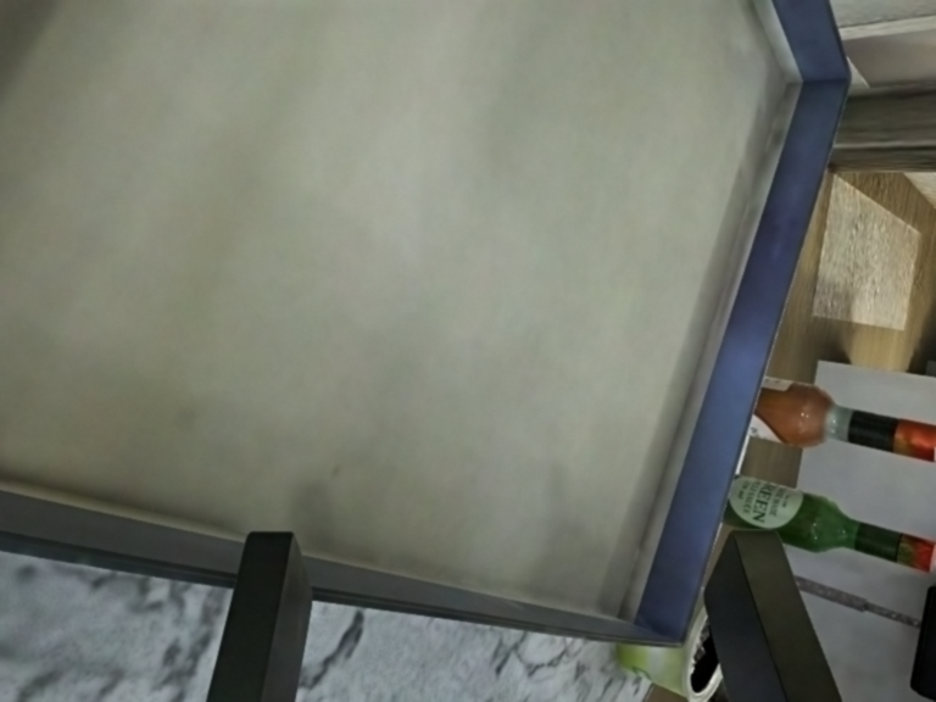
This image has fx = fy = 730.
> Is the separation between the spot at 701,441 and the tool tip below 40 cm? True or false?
true
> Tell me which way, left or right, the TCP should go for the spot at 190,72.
left
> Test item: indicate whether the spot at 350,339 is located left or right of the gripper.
left
